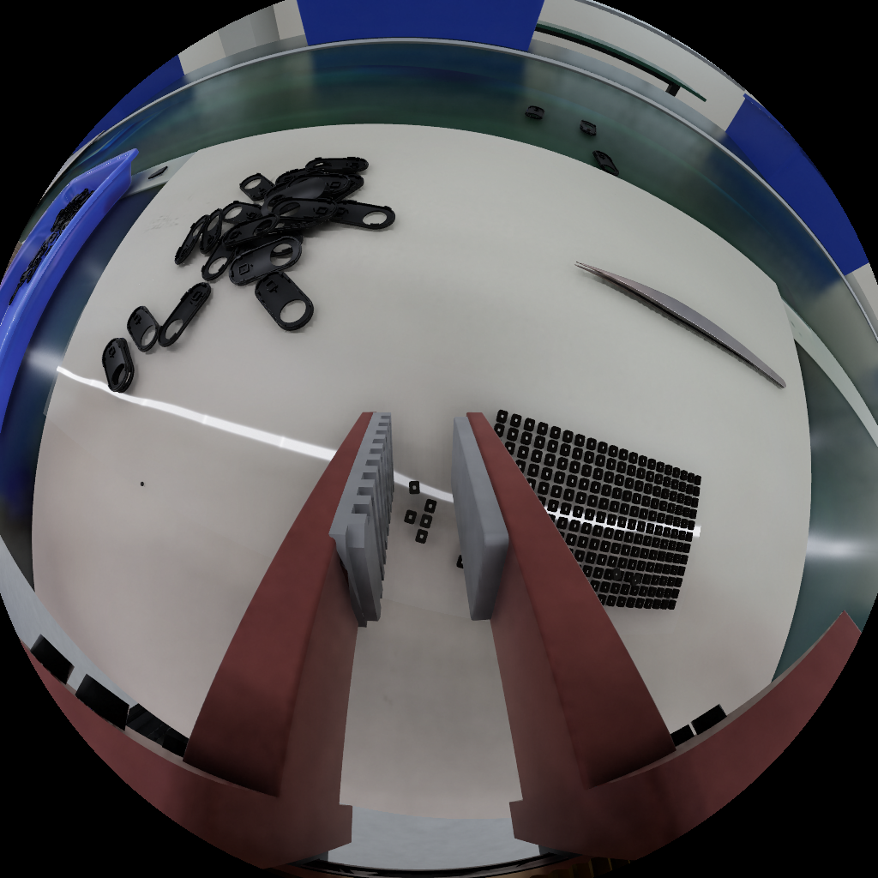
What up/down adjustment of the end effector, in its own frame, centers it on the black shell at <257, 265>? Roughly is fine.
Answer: up by 2 in
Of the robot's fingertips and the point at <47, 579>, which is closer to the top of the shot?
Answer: the robot's fingertips
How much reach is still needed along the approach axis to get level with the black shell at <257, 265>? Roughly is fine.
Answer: 2 in
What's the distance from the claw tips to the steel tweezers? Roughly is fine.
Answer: 6 in
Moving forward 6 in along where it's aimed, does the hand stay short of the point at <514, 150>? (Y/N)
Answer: N
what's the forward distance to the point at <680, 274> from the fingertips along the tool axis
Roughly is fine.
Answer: 3 in
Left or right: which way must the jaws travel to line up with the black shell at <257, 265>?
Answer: left
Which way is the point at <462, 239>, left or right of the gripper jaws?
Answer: right
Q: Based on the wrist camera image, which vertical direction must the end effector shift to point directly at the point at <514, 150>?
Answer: up
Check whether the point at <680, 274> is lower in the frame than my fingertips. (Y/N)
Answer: N
